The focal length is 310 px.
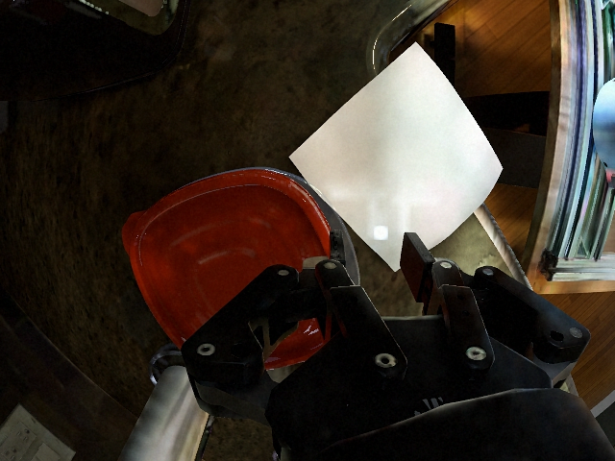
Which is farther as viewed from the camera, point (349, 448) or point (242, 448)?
point (242, 448)

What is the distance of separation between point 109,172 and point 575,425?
375mm

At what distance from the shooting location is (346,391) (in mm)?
70

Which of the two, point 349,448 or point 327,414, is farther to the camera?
point 327,414

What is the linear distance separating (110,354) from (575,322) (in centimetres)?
52.6

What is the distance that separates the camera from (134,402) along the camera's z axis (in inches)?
16.95

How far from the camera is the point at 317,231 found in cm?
19.5

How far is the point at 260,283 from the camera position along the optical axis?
0.367ft

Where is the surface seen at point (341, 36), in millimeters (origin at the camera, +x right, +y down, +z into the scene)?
(29, -165, 231)

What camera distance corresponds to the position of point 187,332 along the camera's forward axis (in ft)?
0.810

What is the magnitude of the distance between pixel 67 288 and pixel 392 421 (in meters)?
0.466

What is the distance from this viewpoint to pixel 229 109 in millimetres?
260

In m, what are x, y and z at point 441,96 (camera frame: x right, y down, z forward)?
(0.120, -0.120, 0.247)

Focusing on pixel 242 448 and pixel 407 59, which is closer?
pixel 407 59

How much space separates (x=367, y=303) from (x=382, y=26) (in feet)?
0.790

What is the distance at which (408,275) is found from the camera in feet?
0.506

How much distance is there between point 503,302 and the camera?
113 millimetres
